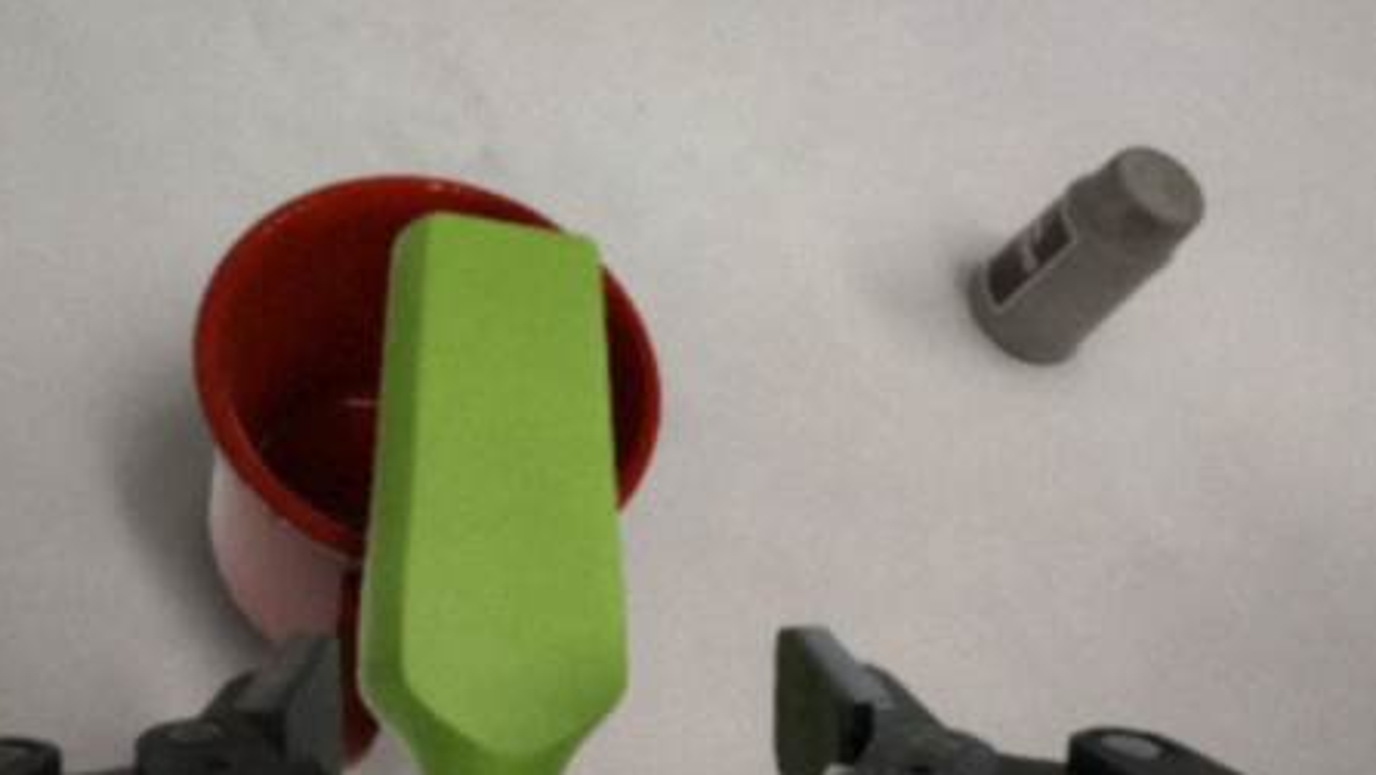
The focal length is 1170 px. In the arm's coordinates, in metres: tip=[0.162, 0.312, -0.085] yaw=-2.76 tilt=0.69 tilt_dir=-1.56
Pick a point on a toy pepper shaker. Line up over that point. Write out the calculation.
Toy pepper shaker: pixel (1072, 288)
Where the gripper would land: (548, 689)
Error right in the picture ≈ 0.190 m
Error up in the picture ≈ 0.164 m
Picture right, in the arm's axes = (cos(yaw), sin(yaw)) = (cos(-2.76), sin(-2.76)) = (-0.928, -0.372)
Picture up, in the arm's axes = (-sin(yaw), cos(yaw)) = (0.372, -0.928)
Move = error right × picture right + error up × picture up = 0.190 × (-0.928, -0.372) + 0.164 × (0.372, -0.928) = (-0.115, -0.223) m
Target = tip + move = (0.162, 0.312) + (-0.115, -0.223) = (0.047, 0.089) m
Distance to move = √((-0.115)² + (-0.223)²) = 0.251 m
Lined up to begin with (within 0.02 m)? 0.251 ≥ 0.02, so no
